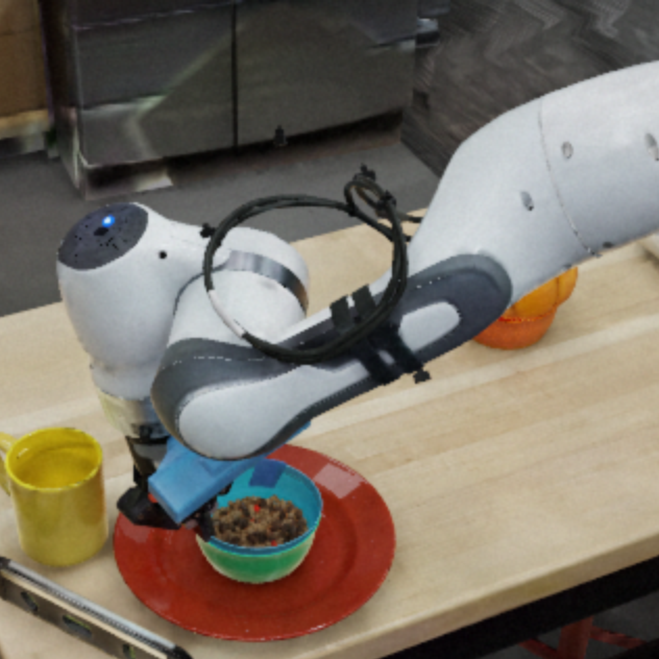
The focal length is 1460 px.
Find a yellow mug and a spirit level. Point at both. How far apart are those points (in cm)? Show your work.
Yellow mug: pixel (53, 466), depth ≈ 135.7 cm
Spirit level: pixel (99, 635), depth ≈ 124.6 cm
Offset across the image ≈ 15.4 cm
Depth offset = 135.7 - 124.6 = 11.1 cm
Total distance = √(offset across the image² + depth offset²) = √(15.4² + 11.1²) = 19.0 cm
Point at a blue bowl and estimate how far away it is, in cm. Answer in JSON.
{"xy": [259, 478], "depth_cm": 136.7}
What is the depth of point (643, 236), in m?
0.920
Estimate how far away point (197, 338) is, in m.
0.977
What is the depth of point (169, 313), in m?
1.052
